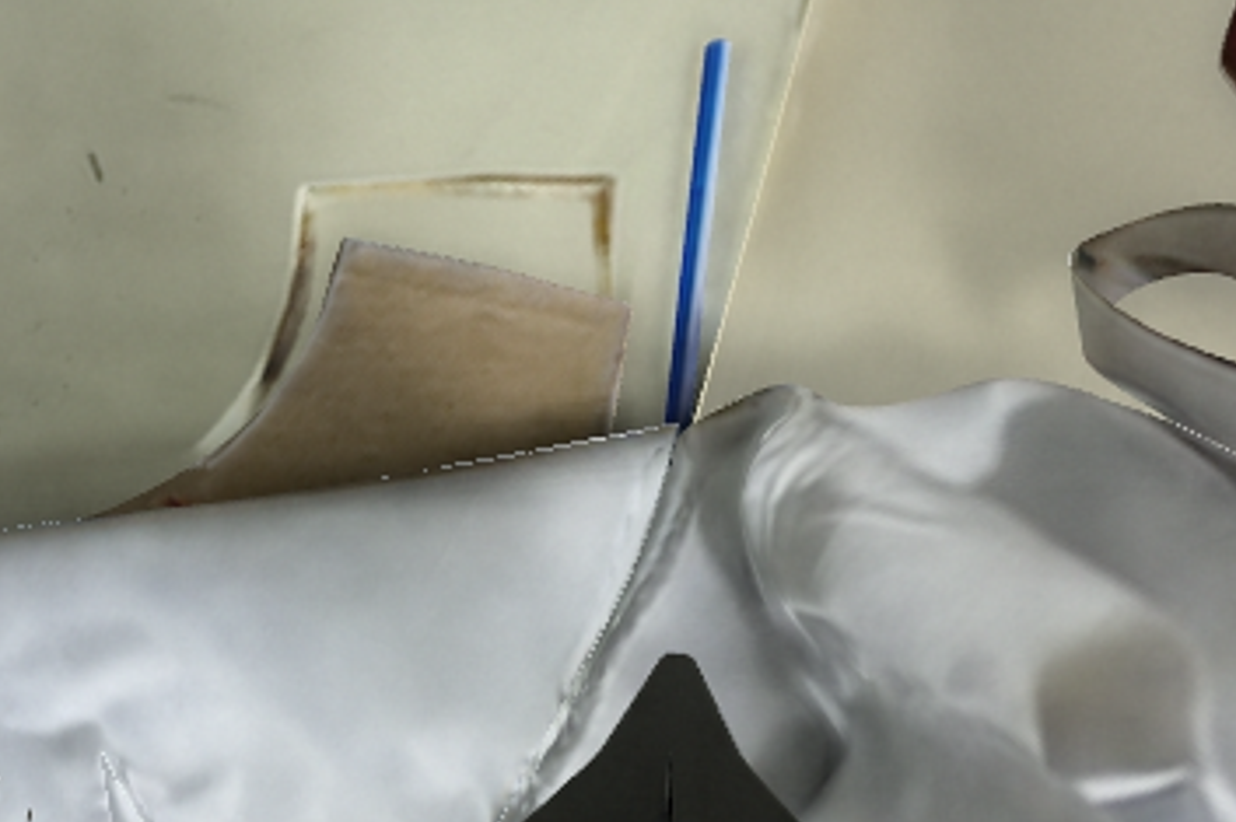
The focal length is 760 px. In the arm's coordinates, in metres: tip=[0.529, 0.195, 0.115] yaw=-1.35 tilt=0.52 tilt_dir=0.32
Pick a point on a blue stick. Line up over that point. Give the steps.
Blue stick: pixel (709, 134)
Where the gripper would land: (691, 644)
Gap right in the image ~ -0.001 m
Gap up in the image ~ 0.115 m
Image right, in the arm's axes = (cos(yaw), sin(yaw)) = (cos(-1.35), sin(-1.35)) = (0.219, -0.976)
Image up, in the arm's axes = (-sin(yaw), cos(yaw)) = (0.976, 0.219)
Move = gap right * image right + gap up * image up = -0.001 * (0.219, -0.976) + 0.115 * (0.976, 0.219) = (0.112, 0.026) m
Target = tip + move = (0.529, 0.195) + (0.112, 0.026) = (0.641, 0.221) m
Distance to move = sqrt(0.112**2 + 0.026**2) = 0.115 m
Already lined up (within 0.02 m)? 0.115 >= 0.02, so no
